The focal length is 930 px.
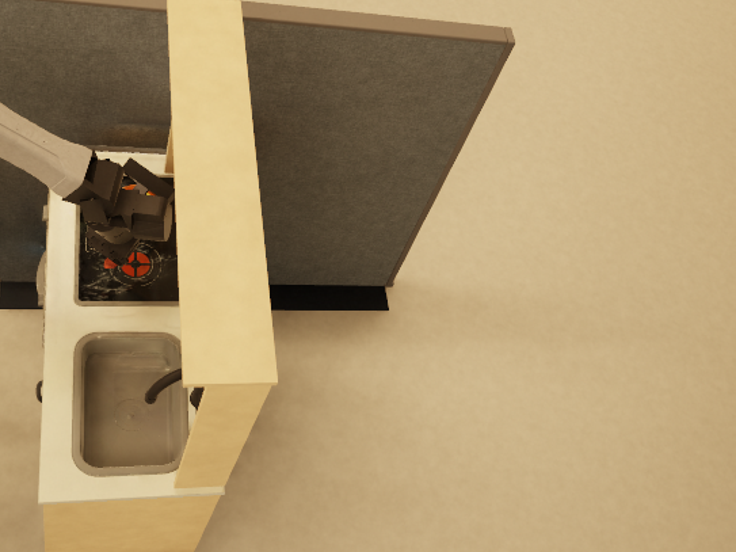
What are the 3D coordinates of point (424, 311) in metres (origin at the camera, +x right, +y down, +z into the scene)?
(0.155, 0.096, 2.555)

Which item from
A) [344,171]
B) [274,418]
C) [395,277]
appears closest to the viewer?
[344,171]

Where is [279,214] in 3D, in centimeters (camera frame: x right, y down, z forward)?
(-20.9, -14.5, 219.8)

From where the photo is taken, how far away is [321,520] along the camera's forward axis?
2185mm

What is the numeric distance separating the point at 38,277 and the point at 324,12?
0.727m

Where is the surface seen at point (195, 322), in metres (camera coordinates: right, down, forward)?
(-0.207, 0.055, 1.118)

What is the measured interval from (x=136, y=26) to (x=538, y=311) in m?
1.459

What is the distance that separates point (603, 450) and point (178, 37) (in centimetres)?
167.0

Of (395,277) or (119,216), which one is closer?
(119,216)

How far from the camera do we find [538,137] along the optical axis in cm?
301.4

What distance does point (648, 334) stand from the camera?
107.44 inches

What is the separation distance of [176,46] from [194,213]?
28.9cm

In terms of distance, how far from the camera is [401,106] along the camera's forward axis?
1950 mm

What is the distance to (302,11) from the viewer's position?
1725mm

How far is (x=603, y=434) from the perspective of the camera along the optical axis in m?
2.515

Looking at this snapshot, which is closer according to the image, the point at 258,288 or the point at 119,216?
the point at 258,288

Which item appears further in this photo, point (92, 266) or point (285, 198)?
point (285, 198)

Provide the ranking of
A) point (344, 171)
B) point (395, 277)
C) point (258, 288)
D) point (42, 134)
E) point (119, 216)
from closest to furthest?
point (258, 288) → point (42, 134) → point (119, 216) → point (344, 171) → point (395, 277)

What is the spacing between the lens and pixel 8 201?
2001 mm

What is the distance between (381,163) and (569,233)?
3.131 feet

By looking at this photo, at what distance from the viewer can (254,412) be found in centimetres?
121.3

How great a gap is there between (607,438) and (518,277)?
0.513 metres

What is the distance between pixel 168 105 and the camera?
1836 mm
